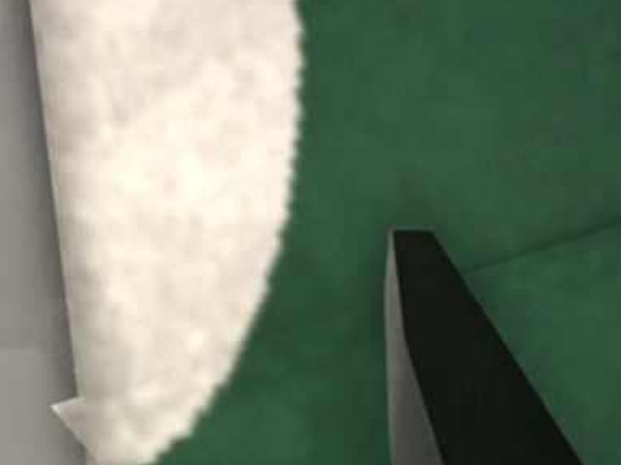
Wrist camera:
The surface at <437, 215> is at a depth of 12 cm.
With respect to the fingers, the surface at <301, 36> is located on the right.
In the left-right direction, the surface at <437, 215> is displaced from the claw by 3 cm to the right.
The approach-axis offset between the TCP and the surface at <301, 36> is 3 cm.
